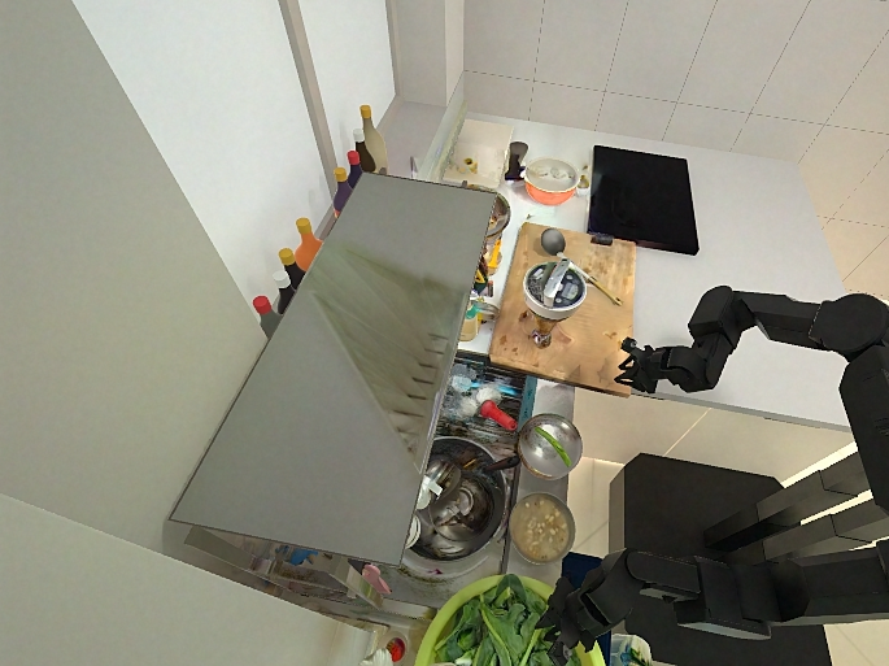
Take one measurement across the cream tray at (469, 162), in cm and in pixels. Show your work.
Actual span: about 21.7 cm
Opposite edges: (454, 146), (504, 160)
Span in the image = sqrt((504 - 454)^2 + (160 - 146)^2) = 52 px
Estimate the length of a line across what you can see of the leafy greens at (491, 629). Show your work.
Actual span: about 13.2 cm
Opposite edges: (463, 609), (525, 654)
Span in the image = sqrt((525 - 463)^2 + (654 - 609)^2) = 77 px
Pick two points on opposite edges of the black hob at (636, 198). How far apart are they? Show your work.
Actual span: about 38.7 cm
Opposite edges: (590, 194), (692, 205)
Span in the image = sqrt((692 - 590)^2 + (205 - 194)^2) = 103 px
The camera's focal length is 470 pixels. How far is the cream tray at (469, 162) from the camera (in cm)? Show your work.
Distance from the camera = focal length * actual span / span in the image = 470 * 21.7 / 52 = 196.1 cm
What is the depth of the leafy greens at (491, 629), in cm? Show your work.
Distance from the camera = focal length * actual span / span in the image = 470 * 13.2 / 77 = 80.6 cm
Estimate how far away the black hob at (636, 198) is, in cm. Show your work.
Distance from the camera = focal length * actual span / span in the image = 470 * 38.7 / 103 = 176.6 cm
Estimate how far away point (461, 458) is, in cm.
135.9
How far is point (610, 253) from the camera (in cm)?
161.7
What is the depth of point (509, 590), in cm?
90.9
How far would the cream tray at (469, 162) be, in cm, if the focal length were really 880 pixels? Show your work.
Distance from the camera = focal length * actual span / span in the image = 880 * 21.7 / 52 = 367.2 cm
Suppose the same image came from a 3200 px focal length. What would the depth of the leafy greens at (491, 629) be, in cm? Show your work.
Distance from the camera = focal length * actual span / span in the image = 3200 * 13.2 / 77 = 548.6 cm
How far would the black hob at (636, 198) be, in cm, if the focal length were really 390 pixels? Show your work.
Distance from the camera = focal length * actual span / span in the image = 390 * 38.7 / 103 = 146.5 cm
